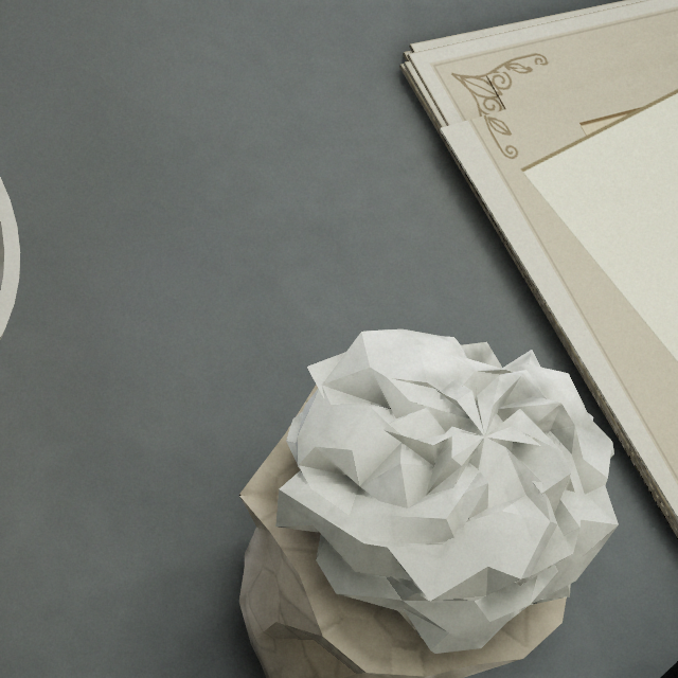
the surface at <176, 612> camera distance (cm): 57.7
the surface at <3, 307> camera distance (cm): 45.7
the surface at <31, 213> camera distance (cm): 62.4
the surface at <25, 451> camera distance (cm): 58.7
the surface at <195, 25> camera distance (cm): 67.4
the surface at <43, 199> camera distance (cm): 62.7
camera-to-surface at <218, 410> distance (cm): 61.1
